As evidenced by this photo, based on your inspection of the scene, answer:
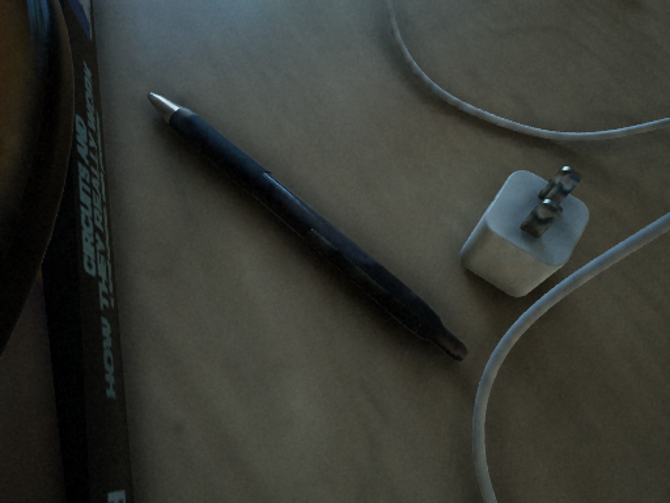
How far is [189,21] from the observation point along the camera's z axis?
0.203 meters

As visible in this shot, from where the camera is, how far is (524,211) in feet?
0.466

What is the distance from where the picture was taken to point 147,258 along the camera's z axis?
16.0 cm

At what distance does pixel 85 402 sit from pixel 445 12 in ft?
0.670

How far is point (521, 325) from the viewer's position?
0.370 feet

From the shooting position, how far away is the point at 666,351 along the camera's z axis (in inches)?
6.15

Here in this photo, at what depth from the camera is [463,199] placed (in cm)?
17.5

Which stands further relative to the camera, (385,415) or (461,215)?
(461,215)

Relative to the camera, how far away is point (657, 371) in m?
0.154

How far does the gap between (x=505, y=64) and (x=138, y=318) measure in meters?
0.175

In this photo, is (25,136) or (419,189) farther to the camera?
(419,189)

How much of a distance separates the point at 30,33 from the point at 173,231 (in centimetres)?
8.7

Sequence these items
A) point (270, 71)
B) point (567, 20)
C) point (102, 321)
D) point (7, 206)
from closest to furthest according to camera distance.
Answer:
point (7, 206)
point (102, 321)
point (270, 71)
point (567, 20)

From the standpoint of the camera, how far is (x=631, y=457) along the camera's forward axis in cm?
14.3

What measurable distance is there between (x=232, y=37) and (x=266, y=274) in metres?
0.107

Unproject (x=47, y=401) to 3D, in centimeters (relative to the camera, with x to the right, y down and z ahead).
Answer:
(-6.5, 3.4, 10.9)

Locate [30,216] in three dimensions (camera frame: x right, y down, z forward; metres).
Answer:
(-0.046, -0.005, 0.073)
